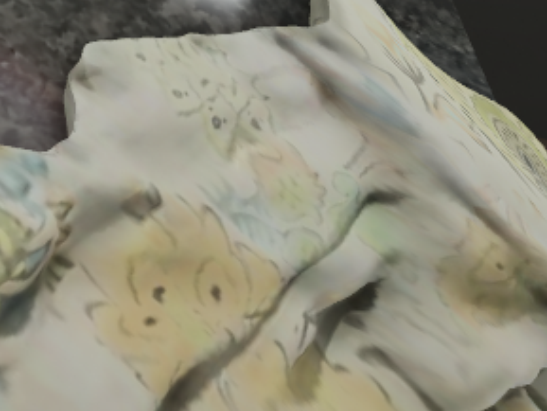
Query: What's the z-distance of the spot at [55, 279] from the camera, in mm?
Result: 377
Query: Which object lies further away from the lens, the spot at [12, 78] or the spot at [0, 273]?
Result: spot at [12, 78]
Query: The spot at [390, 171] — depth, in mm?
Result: 441
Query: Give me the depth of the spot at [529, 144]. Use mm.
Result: 545
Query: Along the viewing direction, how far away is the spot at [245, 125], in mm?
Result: 474
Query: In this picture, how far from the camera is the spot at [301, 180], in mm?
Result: 431
